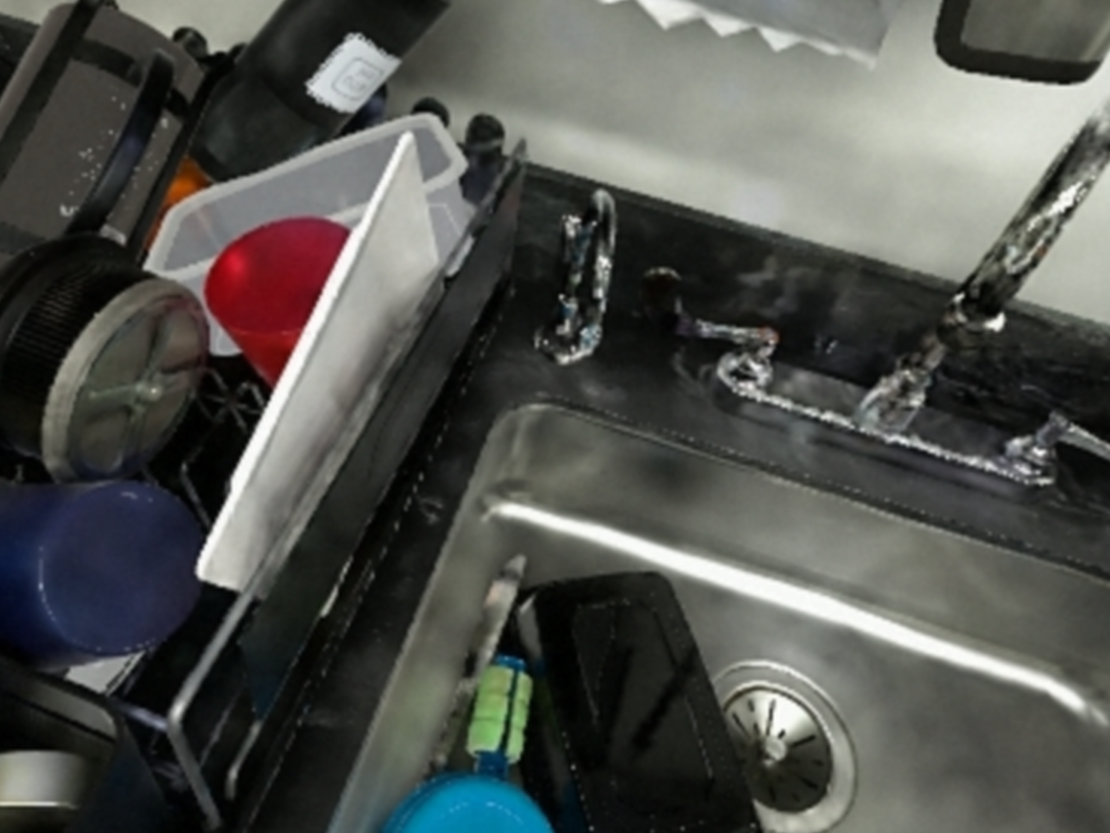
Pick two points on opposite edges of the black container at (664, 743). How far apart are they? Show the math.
Physical size ≈ 14.2 cm
Opposite edges: (523, 778), (723, 712)
Size in the image = √((723 − 523)² + (778 − 712)²) = 211 px
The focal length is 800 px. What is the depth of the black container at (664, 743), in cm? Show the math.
Depth = focal length × physical size / size in the image = 800 × 14.2 / 211 = 53.8 cm
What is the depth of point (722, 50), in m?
0.522
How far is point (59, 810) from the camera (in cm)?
27.8
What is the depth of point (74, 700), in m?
0.264
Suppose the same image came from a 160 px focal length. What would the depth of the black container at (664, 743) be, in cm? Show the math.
Depth = focal length × physical size / size in the image = 160 × 14.2 / 211 = 10.8 cm
